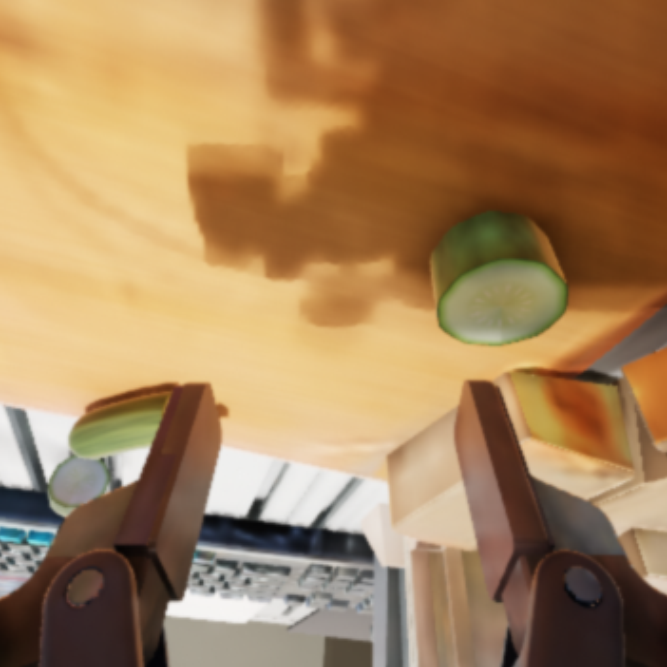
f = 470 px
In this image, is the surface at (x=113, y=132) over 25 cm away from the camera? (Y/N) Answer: N
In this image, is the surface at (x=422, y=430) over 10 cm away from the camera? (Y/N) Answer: Y
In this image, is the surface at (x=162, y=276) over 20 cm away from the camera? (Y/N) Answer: N
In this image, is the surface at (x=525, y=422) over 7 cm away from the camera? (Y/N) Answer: Y
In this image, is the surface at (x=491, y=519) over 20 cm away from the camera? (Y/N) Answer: N
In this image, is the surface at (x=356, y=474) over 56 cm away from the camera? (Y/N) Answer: N
